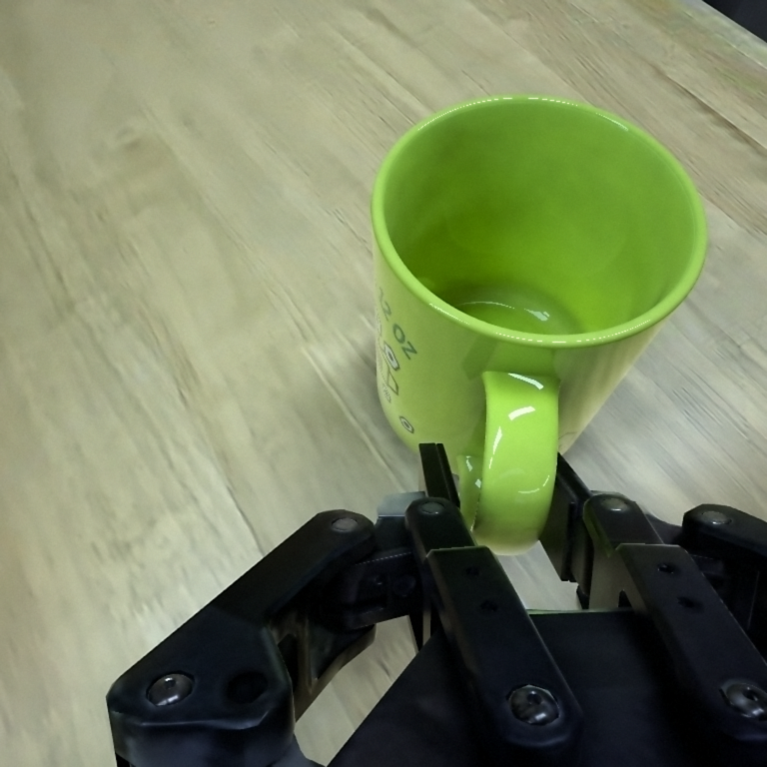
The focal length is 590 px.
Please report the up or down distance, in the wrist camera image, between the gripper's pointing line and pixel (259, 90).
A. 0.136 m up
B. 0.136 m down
A
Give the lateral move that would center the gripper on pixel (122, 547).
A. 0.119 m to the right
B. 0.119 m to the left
B
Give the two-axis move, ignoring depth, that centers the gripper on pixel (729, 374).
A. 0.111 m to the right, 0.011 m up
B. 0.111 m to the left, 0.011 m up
A
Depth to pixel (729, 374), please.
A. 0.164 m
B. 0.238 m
B
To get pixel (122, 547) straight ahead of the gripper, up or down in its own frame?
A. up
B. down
B
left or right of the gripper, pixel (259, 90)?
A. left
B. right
A
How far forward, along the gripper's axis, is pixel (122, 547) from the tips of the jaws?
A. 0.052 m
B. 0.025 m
B
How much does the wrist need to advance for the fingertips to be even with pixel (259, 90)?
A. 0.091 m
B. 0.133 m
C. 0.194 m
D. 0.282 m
C
